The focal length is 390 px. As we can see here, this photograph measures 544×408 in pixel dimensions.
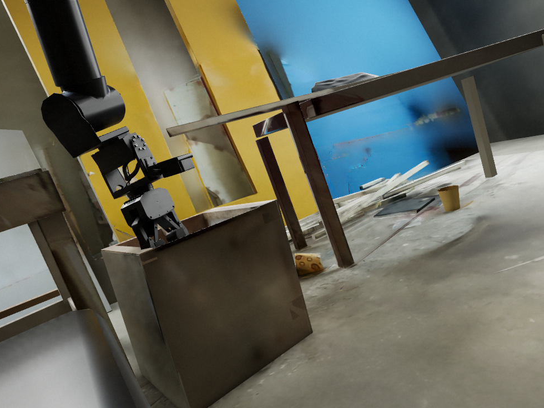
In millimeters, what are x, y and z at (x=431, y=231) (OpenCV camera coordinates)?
(556, 95, 1341)

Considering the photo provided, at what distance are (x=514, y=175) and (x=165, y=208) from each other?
166.1cm

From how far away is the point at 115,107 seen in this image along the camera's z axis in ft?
2.41

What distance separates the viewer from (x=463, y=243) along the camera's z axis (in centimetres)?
113.3

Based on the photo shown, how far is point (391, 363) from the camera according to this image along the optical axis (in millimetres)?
682

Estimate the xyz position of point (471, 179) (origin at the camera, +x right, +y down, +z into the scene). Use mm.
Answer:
(1016, -124, 1950)

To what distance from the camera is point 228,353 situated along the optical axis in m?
0.77

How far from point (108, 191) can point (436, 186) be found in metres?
1.58

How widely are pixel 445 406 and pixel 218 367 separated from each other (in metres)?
0.41

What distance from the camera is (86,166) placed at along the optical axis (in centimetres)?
164.2

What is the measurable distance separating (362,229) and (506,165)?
98.0cm

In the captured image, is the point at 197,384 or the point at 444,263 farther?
the point at 444,263

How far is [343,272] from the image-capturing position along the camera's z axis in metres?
1.21

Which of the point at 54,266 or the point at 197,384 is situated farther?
the point at 54,266

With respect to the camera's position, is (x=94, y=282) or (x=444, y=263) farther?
(x=94, y=282)

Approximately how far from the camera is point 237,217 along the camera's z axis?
2.640 ft

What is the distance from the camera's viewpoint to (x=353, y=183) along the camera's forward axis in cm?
226.5
